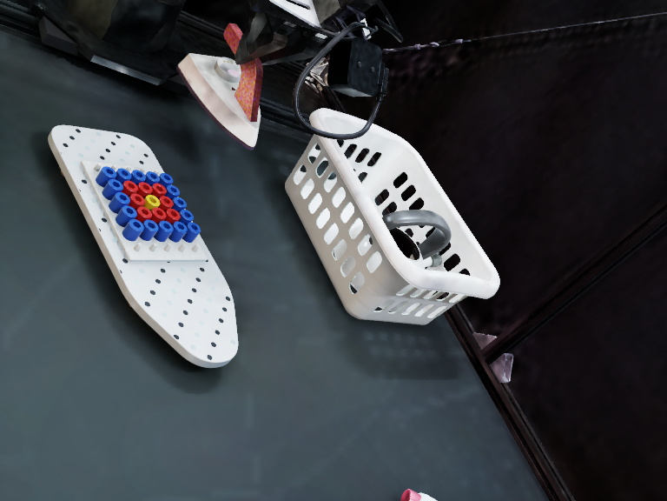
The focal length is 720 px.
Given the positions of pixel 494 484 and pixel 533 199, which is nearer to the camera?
pixel 494 484

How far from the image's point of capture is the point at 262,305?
739 mm

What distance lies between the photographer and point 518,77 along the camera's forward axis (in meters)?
0.98

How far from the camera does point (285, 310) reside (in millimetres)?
758

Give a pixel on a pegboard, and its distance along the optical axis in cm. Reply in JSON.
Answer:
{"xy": [129, 192], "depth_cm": 65.3}

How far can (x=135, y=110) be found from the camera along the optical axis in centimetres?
83.7

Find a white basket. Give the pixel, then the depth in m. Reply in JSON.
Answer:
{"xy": [333, 213], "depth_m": 0.849}

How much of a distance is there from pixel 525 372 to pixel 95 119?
1.938ft

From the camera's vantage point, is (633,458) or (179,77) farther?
(179,77)

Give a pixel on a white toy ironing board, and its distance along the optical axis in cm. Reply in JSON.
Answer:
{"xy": [164, 300], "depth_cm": 61.2}

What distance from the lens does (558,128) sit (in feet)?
3.03

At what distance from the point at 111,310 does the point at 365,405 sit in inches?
10.84

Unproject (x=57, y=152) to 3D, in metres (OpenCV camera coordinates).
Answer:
(-0.252, -0.089, 0.659)

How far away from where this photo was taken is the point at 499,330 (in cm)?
94.0

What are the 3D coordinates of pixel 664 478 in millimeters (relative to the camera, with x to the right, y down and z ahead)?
(353, 243, 768)

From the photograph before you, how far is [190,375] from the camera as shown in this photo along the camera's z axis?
61.1 cm

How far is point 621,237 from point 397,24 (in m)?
0.54

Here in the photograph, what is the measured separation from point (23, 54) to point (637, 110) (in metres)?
0.70

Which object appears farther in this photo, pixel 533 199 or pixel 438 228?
pixel 533 199

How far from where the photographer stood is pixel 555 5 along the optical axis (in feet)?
3.13
